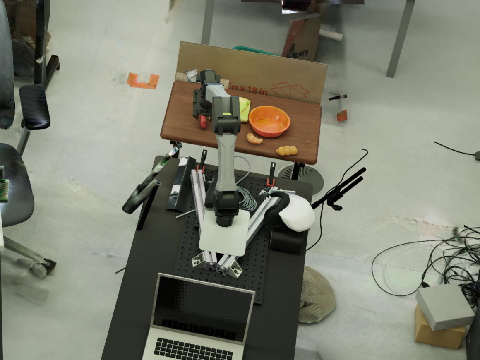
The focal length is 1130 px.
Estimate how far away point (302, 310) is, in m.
4.699
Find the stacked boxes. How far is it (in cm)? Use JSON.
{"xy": [442, 326], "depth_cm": 458.7}
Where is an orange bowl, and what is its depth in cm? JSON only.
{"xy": [270, 125], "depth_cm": 441.6}
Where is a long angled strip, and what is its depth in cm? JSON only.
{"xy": [183, 170], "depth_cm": 419.9}
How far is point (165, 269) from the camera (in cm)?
384.9
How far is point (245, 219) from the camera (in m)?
3.992
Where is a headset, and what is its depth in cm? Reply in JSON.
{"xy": [292, 207], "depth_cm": 393.6}
